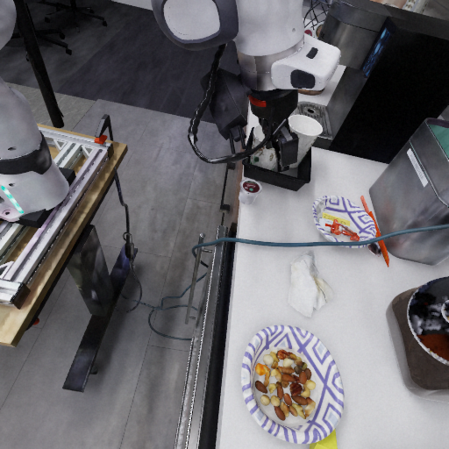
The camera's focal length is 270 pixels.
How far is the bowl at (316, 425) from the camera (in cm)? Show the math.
True size ≈ 15.1 cm
Edges: (241, 384), (342, 384)
Size in the image = 342 − 241 = 101 px
Distance from the camera = focal length × true size / size in the image = 270 × 15.1 / 101 = 40.4 cm
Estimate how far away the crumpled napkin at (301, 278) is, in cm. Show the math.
True size ≈ 10.7 cm
Edges: (292, 259), (317, 310)
Size in the image = √((317 − 292)² + (310 − 259)²) = 57 px
Distance from the camera = focal length × true size / size in the image = 270 × 10.7 / 57 = 50.7 cm
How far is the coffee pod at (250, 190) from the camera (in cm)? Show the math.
True size ≈ 5.9 cm
Edges: (248, 205), (252, 179)
Size in the image = √((252 − 248)² + (205 − 179)²) = 26 px
Distance from the camera = focal length × true size / size in the image = 270 × 5.9 / 26 = 61.3 cm
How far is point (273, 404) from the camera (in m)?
0.397
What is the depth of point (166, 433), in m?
1.033
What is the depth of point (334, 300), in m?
0.529
